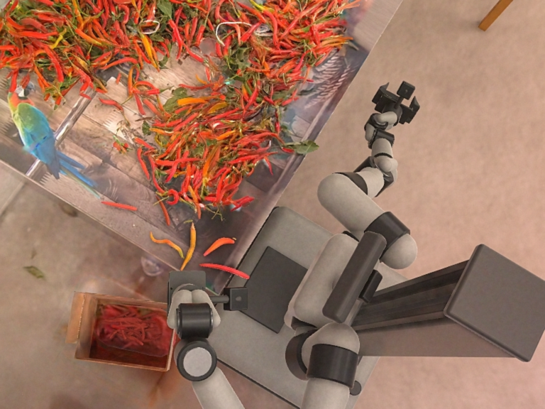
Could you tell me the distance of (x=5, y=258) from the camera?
2.011m

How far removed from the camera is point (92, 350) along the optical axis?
6.497 ft

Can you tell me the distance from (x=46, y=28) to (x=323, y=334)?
843 mm

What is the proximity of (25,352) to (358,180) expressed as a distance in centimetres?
114.2

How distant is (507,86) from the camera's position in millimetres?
2331

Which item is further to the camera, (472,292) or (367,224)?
(367,224)

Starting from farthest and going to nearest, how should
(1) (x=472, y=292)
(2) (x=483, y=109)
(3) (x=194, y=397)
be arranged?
(2) (x=483, y=109)
(3) (x=194, y=397)
(1) (x=472, y=292)

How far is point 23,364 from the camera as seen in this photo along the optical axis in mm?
1953

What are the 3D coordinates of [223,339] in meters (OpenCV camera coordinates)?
(-0.135, 0.370, 1.841)

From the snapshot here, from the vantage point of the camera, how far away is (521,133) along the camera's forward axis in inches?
90.53

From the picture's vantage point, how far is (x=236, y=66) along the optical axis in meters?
1.454

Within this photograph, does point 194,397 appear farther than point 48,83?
Yes

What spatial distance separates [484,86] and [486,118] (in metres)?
0.119

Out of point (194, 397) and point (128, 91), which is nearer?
point (128, 91)

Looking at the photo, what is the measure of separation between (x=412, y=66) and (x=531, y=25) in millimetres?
478

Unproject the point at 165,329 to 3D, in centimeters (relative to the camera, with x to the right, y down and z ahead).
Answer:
(-31.0, 36.3, 194.8)

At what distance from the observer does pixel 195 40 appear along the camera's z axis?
1.466m

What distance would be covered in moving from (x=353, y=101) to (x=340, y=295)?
118.5 centimetres

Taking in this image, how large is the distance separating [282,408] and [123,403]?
470mm

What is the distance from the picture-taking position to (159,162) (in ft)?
4.536

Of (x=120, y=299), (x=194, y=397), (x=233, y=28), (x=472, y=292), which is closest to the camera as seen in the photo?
(x=472, y=292)

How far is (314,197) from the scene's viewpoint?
216.4 centimetres

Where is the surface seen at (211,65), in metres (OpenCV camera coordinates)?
(-0.132, -0.301, 1.458)
